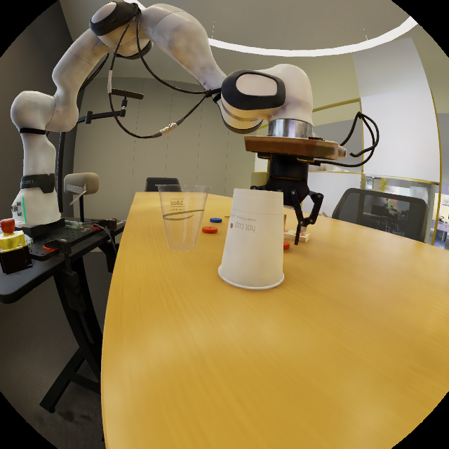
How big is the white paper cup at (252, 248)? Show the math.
True span ≈ 11.1 cm
Opposite edges: (250, 289), (256, 190)
Apparent span = √((256 - 250)² + (289 - 190)²) = 99 px
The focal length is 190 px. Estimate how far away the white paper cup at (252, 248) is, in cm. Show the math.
Distance = focal length × true span / apparent span = 190 × 11.1 / 99 = 21.3 cm
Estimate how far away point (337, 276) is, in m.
0.24
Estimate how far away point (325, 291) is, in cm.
20.1
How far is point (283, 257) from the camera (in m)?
0.32
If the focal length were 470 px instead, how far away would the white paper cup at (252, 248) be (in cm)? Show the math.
Distance = focal length × true span / apparent span = 470 × 11.1 / 99 = 52.7 cm
